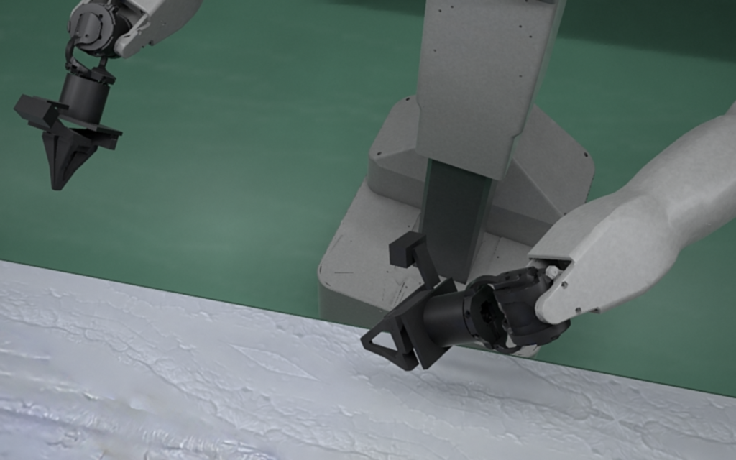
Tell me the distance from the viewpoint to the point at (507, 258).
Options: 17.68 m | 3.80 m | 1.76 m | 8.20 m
1.76 m

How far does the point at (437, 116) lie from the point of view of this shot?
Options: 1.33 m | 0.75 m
1.33 m

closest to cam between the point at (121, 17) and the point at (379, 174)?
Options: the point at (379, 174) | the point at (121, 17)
the point at (121, 17)

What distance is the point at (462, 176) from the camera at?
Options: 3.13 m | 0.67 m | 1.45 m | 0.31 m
1.45 m

